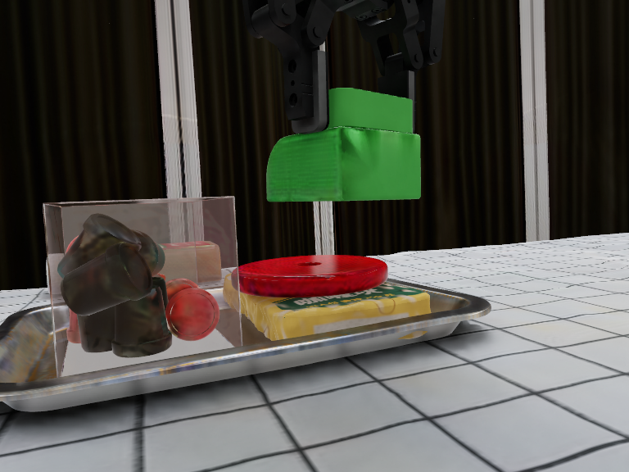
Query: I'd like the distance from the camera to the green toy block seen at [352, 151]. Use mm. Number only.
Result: 235
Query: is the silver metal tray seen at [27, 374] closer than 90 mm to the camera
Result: nope
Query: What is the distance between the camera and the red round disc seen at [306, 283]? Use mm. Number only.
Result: 255
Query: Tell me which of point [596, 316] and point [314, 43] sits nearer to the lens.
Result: point [314, 43]
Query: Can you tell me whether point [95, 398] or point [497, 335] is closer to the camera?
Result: point [95, 398]
